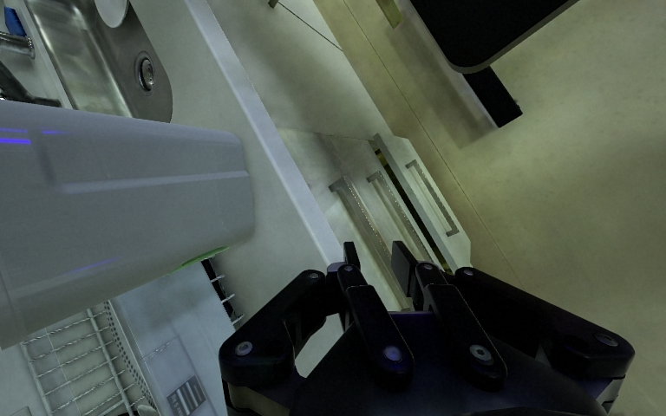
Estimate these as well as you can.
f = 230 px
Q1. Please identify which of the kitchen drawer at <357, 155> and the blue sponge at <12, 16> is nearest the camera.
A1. the kitchen drawer

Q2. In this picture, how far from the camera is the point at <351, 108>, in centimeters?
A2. approximately 68.6 centimeters

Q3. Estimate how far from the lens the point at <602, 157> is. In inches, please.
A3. approximately 28.0 inches

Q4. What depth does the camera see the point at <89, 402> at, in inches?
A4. approximately 18.8 inches

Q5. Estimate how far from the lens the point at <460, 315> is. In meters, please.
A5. approximately 0.083 meters

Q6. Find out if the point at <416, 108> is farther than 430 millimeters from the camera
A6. yep

